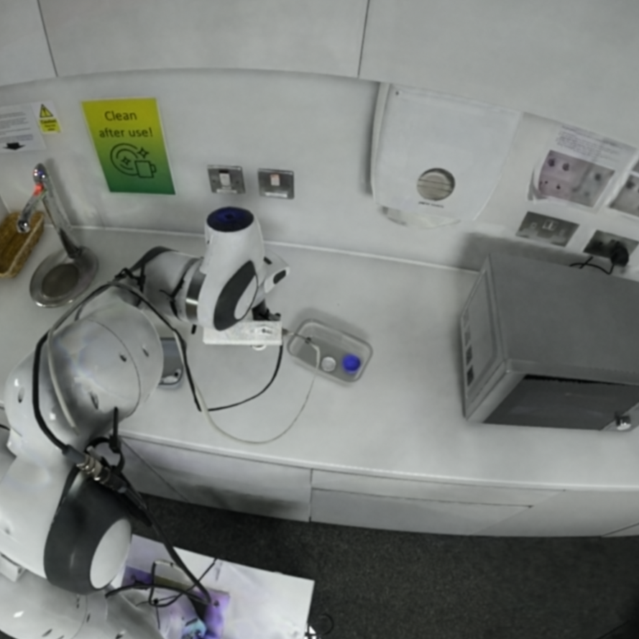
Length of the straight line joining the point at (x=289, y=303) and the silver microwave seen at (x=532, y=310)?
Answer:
22.3 inches
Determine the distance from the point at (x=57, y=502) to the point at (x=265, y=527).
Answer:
58.1 inches
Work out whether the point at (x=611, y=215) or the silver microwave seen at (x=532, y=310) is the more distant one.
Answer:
the point at (x=611, y=215)
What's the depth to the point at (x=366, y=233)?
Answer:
45.2 inches
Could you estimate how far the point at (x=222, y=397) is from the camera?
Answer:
38.1 inches
